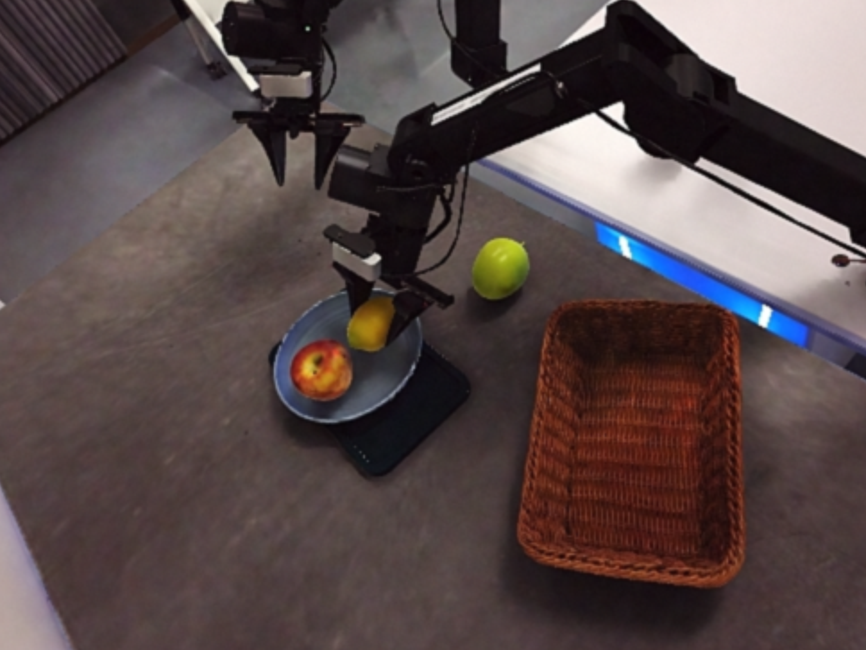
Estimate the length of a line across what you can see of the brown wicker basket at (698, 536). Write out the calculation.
Physical size: about 19.8 cm
Edge pixels: (531, 425), (742, 450)
Size in pixels = sqrt((742 - 531)^2 + (450 - 425)^2) = 212 px
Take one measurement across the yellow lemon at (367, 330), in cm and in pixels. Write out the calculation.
Physical size: about 6.5 cm
Edge pixels: (362, 349), (378, 297)
Size in pixels = sqrt((378 - 362)^2 + (349 - 297)^2) = 54 px
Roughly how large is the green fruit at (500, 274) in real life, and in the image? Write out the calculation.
Physical size: about 7.5 cm
Edge pixels: (500, 238), (500, 298)
Size in pixels = 298 - 238 = 60 px
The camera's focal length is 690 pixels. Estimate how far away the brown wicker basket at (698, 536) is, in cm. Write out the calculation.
Distance = focal length * physical size / size in pixels = 690 * 19.8 / 212 = 64.4 cm
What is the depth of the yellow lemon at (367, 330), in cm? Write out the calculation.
Distance = focal length * physical size / size in pixels = 690 * 6.5 / 54 = 83.1 cm
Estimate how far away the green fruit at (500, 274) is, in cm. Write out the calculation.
Distance = focal length * physical size / size in pixels = 690 * 7.5 / 60 = 86.2 cm
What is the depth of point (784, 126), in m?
0.62
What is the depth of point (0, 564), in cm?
79.8
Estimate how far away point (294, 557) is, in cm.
76.3
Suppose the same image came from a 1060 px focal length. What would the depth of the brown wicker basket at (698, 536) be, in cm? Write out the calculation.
Distance = focal length * physical size / size in pixels = 1060 * 19.8 / 212 = 99.0 cm
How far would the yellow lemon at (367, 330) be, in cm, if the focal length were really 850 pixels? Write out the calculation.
Distance = focal length * physical size / size in pixels = 850 * 6.5 / 54 = 102.3 cm
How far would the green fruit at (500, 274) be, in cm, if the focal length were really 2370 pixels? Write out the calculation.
Distance = focal length * physical size / size in pixels = 2370 * 7.5 / 60 = 296.2 cm
